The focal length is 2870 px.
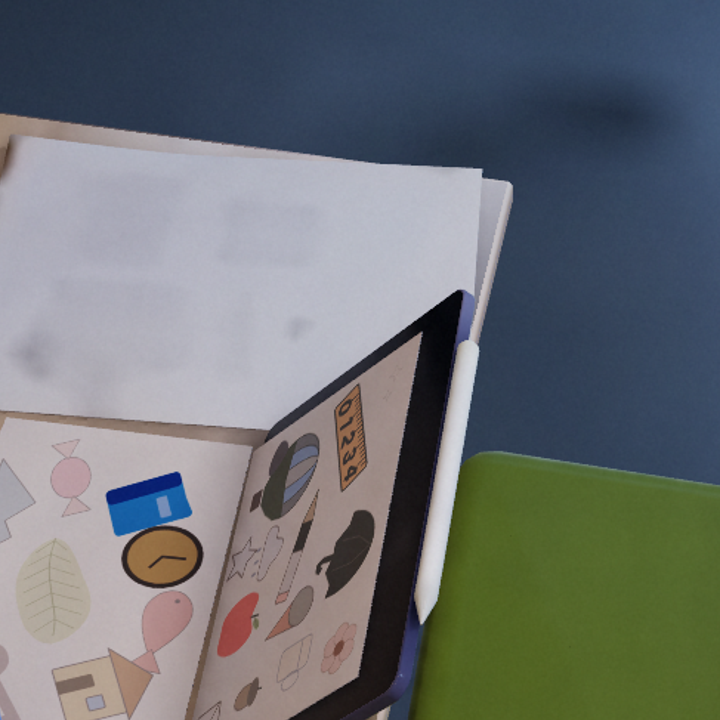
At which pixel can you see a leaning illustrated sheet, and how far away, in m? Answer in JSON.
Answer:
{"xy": [252, 664], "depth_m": 1.457}

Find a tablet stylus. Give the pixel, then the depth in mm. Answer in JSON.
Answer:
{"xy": [441, 512], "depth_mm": 1375}

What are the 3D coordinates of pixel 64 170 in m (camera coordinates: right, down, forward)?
(-0.179, -0.114, 1.734)

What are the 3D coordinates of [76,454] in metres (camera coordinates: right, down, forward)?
(-0.158, 0.053, 1.597)

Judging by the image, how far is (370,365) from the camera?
1527 millimetres

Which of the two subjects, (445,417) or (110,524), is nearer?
(445,417)

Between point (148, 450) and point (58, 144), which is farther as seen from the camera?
point (58, 144)

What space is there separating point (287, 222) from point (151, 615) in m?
0.29

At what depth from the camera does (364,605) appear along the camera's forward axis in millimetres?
1386

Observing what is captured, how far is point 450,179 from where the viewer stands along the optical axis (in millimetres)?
1724

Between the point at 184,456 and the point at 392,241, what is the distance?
196 mm

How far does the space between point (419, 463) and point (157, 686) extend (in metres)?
0.20

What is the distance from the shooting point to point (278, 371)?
64.19 inches

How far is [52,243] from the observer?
5.579 ft

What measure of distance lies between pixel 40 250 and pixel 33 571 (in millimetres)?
234

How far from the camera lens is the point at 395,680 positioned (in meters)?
1.32

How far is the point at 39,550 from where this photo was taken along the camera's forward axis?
1.55 metres

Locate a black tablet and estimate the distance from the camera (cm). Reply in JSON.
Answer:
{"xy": [386, 626], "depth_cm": 135.8}

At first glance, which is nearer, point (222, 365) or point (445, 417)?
point (445, 417)

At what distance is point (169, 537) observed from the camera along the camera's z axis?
155.7 centimetres
